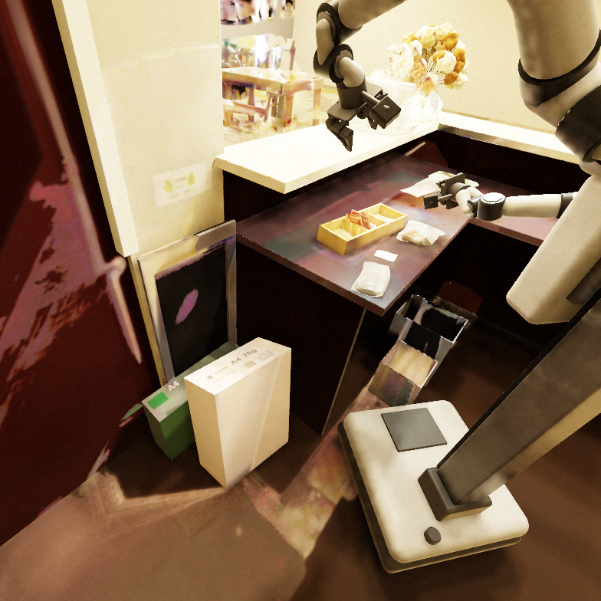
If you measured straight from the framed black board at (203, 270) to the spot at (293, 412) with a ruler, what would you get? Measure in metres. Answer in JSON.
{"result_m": 0.78}

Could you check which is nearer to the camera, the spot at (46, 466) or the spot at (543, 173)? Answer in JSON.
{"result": "spot at (46, 466)"}

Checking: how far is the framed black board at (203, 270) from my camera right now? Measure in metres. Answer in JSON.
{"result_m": 1.05}

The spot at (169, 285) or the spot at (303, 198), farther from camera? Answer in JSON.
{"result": "spot at (303, 198)"}

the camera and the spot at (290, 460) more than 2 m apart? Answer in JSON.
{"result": false}

